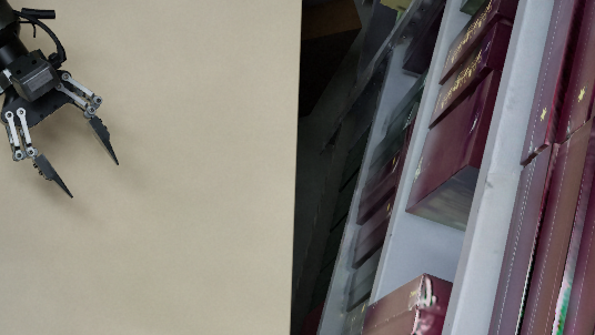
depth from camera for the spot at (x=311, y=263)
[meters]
2.05 m
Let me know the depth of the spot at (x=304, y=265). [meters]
2.05 m
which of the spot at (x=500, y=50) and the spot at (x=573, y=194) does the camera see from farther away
the spot at (x=500, y=50)
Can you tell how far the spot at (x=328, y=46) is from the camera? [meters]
1.96 m
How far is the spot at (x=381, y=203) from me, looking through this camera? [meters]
1.59 m
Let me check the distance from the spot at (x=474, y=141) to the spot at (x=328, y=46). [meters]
0.83 m
